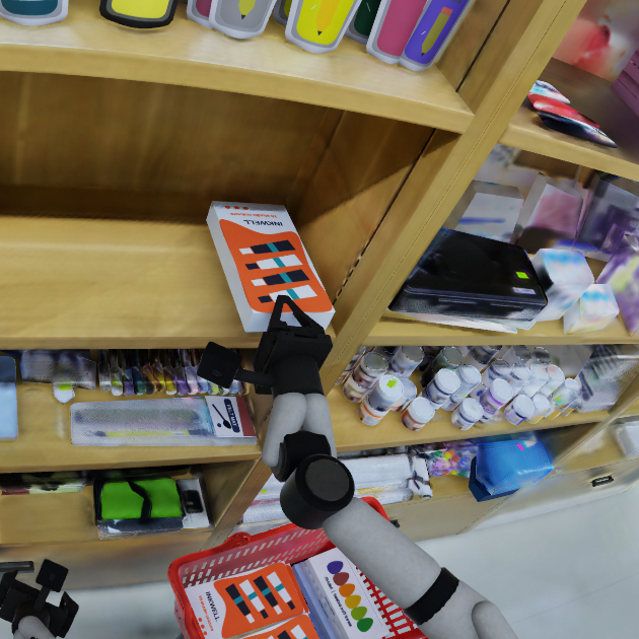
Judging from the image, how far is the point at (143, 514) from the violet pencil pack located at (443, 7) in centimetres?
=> 114.6
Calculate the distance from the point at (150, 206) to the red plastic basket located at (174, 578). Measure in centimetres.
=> 59.8
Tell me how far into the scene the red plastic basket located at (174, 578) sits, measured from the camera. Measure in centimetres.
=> 97.2
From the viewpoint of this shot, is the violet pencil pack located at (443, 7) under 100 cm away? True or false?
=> True
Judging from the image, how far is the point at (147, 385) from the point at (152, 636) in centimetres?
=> 88.0
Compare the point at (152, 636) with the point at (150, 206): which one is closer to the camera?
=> point at (150, 206)
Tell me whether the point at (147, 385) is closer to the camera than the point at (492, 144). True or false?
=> False
